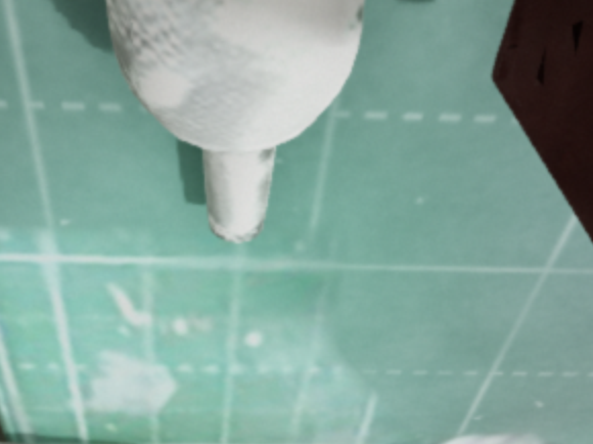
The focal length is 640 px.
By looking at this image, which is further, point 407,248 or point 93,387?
point 93,387

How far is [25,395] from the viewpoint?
0.512 feet

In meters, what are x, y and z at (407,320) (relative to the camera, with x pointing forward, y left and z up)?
(0.146, -0.024, -0.021)

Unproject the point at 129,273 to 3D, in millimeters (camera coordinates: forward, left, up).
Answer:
(128, 34, -10)

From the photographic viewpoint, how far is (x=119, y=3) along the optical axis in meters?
0.07

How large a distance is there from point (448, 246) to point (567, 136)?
6.4 centimetres

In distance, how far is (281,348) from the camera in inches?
5.91

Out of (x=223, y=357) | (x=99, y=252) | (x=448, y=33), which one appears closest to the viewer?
(x=448, y=33)

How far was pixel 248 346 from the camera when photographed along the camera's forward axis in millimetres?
149

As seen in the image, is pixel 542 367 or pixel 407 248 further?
pixel 542 367

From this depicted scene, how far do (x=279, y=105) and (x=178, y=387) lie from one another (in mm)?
104

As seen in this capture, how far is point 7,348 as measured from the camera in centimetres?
14.2

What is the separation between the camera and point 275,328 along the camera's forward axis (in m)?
0.14

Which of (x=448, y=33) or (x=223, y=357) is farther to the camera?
(x=223, y=357)

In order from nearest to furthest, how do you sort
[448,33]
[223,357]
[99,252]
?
[448,33] → [99,252] → [223,357]

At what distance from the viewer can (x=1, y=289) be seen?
0.13 metres

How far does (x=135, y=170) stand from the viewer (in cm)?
11.0

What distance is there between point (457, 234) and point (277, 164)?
0.04 metres

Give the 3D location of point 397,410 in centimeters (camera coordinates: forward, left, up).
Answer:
(17.3, -2.6, -4.8)

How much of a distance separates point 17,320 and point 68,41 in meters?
0.07

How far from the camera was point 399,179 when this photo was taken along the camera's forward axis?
0.12 metres

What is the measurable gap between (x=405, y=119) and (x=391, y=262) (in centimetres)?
3.6

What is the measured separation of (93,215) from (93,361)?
0.05m
